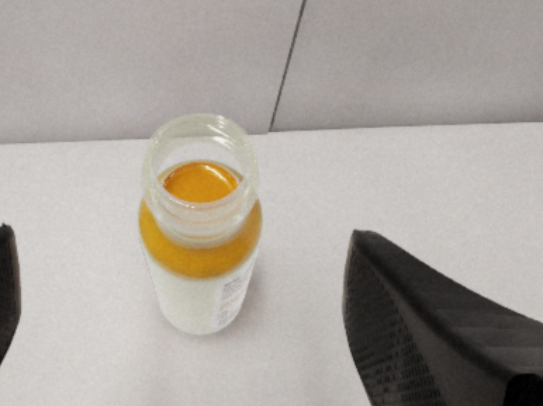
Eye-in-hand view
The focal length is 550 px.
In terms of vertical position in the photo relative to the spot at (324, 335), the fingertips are further up.
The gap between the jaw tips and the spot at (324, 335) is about 23.6 centimeters.
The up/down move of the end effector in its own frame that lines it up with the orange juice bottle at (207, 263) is 4.3 centimeters down.
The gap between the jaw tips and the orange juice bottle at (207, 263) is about 8.7 centimeters.
